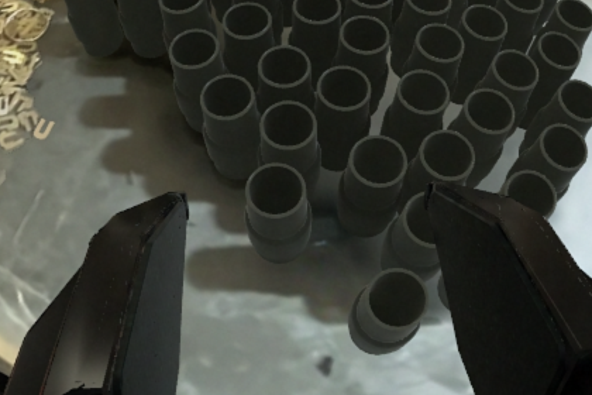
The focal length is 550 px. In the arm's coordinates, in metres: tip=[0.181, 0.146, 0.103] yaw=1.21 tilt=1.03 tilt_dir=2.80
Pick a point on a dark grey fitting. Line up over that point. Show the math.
Dark grey fitting: at (382, 326)
Going straight down, the gripper lands at: (303, 327)
Offset right in the image ≈ 0.024 m
Offset up in the image ≈ -0.011 m
Image right, in the arm's axes = (cos(yaw), sin(yaw)) = (cos(1.21), sin(1.21)) = (0.353, 0.936)
Image up, in the arm's axes = (-sin(yaw), cos(yaw)) = (-0.936, 0.353)
Move = offset right * image right + offset up * image up = 0.024 * (0.353, 0.936) + (-0.011) * (-0.936, 0.353) = (0.019, 0.019) m
Target = tip + move = (0.181, 0.146) + (0.019, 0.019) = (0.200, 0.165) m
Length of the move = sqrt(0.019^2 + 0.019^2) = 0.027 m
Lined up already (within 0.02 m)? 0.027 >= 0.02, so no
